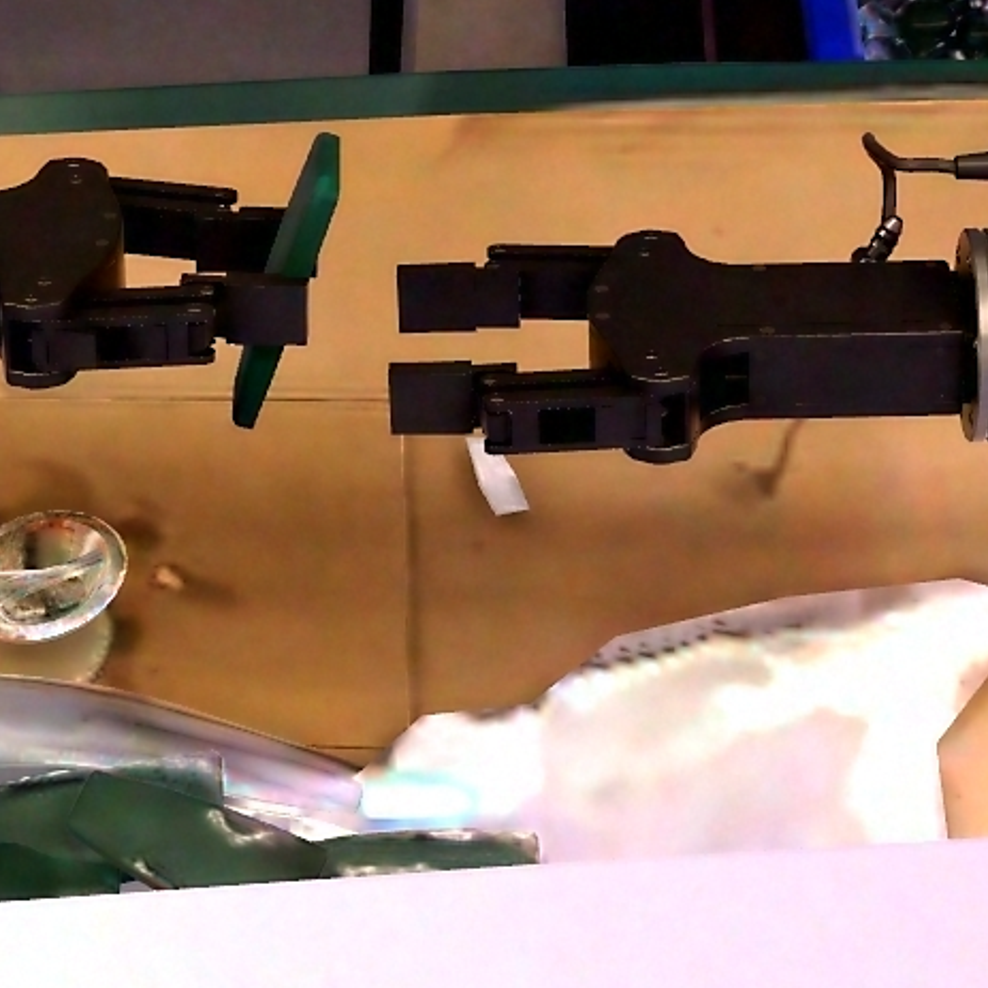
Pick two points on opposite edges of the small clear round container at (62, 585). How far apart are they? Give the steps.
Physical size ≈ 4.2 cm
Edge pixels: (10, 520), (70, 633)
Size in the image = √((70 - 10)² + (633 - 520)²) = 128 px
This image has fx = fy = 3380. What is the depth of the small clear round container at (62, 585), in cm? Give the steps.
Distance = focal length · physical size / size in the image = 3380 · 4.2 / 128 = 110.9 cm
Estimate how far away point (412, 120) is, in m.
1.197
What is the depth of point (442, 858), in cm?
106.9
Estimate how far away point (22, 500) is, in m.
1.130
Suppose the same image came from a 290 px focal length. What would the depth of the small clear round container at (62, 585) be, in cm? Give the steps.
Distance = focal length · physical size / size in the image = 290 · 4.2 / 128 = 9.5 cm
